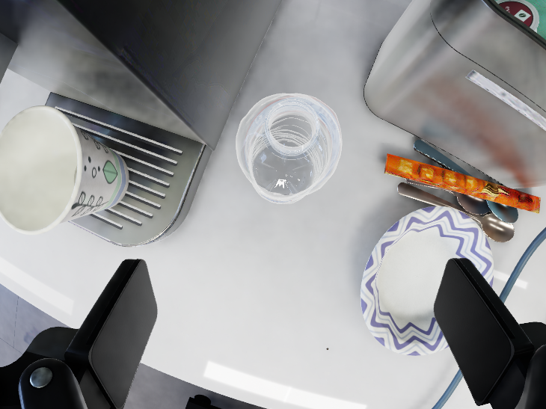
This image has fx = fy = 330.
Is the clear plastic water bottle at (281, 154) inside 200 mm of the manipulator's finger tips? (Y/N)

Y

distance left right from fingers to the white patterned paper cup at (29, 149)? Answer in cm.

20.6 cm to the left

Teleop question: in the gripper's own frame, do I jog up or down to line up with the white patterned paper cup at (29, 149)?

up

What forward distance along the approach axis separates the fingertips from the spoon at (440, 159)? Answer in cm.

22.9 cm

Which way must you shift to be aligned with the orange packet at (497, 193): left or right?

right

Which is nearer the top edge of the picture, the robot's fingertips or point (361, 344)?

the robot's fingertips

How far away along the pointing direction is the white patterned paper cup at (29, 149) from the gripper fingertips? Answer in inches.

5.1 in

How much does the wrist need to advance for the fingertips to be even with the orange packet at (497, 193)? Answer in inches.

8.0 in

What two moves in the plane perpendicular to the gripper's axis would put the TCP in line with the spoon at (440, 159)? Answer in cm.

16.5 cm to the right, 3.0 cm down

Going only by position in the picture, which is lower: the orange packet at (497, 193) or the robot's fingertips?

the robot's fingertips

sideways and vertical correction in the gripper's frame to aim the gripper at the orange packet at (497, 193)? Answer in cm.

23.2 cm to the right, 5.6 cm down

